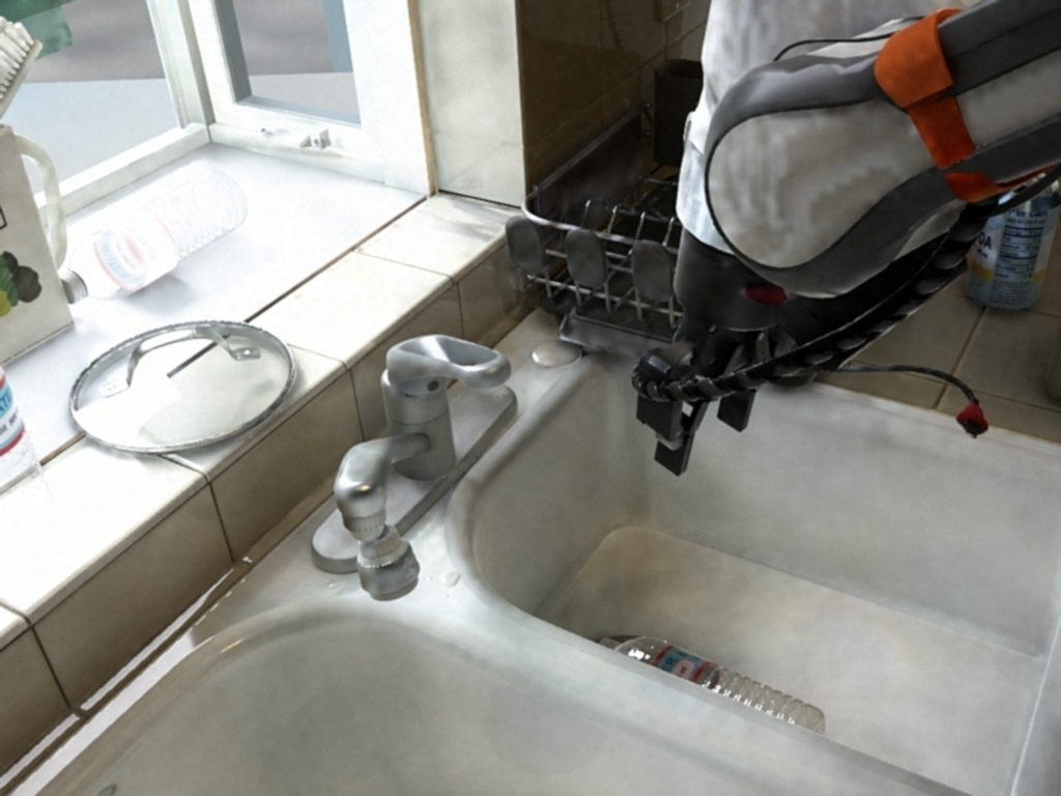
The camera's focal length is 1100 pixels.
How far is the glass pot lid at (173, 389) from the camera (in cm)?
80.0
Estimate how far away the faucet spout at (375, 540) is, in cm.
66.3
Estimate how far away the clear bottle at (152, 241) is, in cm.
94.3
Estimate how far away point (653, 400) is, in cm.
65.8
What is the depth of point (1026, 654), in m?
0.956
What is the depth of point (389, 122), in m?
1.090
